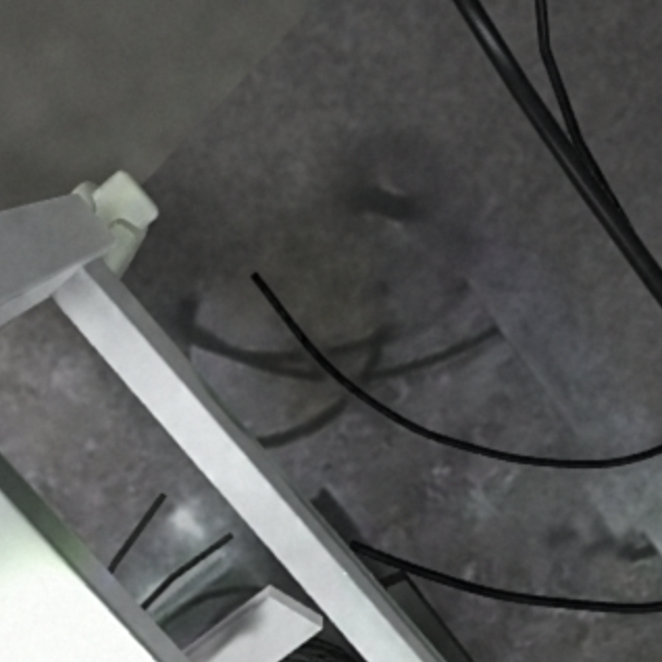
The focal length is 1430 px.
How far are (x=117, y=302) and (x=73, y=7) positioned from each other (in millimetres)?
284

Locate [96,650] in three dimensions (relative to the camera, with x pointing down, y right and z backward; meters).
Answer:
(0.096, -0.070, -0.421)

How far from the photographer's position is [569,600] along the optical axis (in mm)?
1177

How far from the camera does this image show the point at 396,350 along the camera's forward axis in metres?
1.16

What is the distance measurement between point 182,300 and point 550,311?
0.29 m

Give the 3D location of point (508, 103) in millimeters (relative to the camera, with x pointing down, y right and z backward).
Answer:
(-175, 137, -1130)

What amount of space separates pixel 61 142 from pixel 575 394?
455mm

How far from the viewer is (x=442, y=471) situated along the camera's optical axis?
1.17 meters

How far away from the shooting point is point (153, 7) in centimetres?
111.9

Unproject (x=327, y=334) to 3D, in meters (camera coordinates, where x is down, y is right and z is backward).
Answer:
(0.003, -0.003, -1.153)

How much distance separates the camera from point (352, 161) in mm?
1135

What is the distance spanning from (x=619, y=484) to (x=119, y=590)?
0.79m

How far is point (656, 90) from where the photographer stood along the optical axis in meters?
1.13

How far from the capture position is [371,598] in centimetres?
98.6

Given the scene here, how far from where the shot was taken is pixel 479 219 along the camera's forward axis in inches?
44.96

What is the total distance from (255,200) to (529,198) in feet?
0.71

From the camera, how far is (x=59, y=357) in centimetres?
115.4
